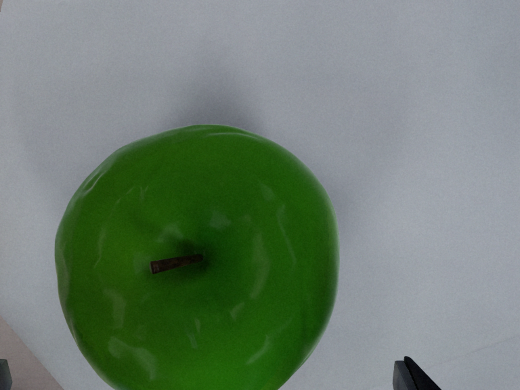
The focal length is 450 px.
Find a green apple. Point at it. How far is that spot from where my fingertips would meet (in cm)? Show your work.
Where the fingertips would meet: at (192, 387), depth ≈ 10.4 cm
Green apple: at (158, 256), depth ≈ 10.8 cm
Forward = object depth - fingertip depth = 10.8 - 10.4 = 0.4 cm
Right of the fingertips ≈ -0.9 cm
Down from the fingertips ≈ -3.0 cm
Distance = √(forward² + right² + down²) = √(0.4² + (-0.9)² + (-3.0)²) = 3.2 cm
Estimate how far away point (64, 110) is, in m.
0.16
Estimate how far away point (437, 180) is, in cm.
17.7
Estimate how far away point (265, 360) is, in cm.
10.4
